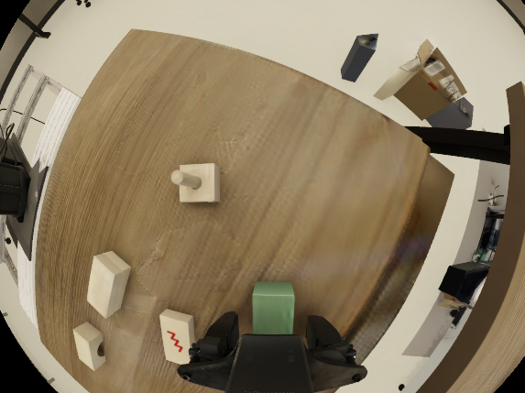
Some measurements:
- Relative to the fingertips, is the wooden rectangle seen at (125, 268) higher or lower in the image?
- Higher
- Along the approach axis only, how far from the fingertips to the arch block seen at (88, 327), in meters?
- 0.014 m
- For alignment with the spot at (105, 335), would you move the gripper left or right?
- Left
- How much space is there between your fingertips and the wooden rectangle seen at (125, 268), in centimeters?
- 14.5 cm
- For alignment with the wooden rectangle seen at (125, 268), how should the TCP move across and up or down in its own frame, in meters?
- 0.141 m to the left / 0.032 m up
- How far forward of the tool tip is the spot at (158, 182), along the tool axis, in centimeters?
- 2.1 cm
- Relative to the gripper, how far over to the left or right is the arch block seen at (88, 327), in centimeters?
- 23.4 cm to the left
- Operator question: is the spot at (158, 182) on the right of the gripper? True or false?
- False
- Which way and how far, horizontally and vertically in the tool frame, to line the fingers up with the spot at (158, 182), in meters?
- 0.104 m to the left / 0.116 m up
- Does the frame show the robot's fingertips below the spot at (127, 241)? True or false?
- True
